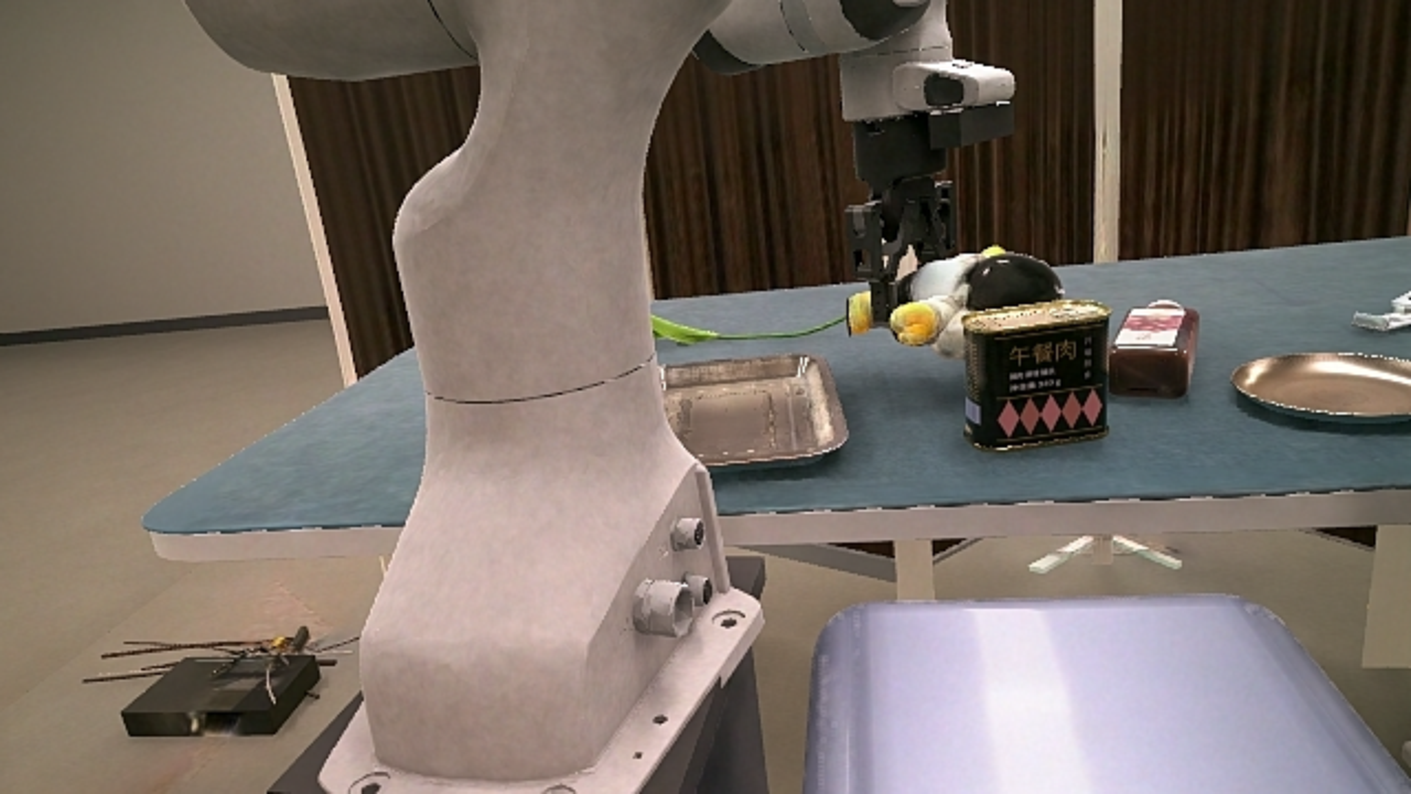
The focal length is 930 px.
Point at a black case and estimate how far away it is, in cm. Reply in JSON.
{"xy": [206, 702], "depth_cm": 167.7}
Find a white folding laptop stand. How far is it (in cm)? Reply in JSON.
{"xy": [1368, 323], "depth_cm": 81.4}
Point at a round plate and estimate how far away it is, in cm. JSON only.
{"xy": [1326, 387], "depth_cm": 69.7}
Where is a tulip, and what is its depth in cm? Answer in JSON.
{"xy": [677, 331], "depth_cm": 104.4}
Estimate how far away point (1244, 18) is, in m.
1.374
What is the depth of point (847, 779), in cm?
32.6
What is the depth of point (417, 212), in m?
0.382
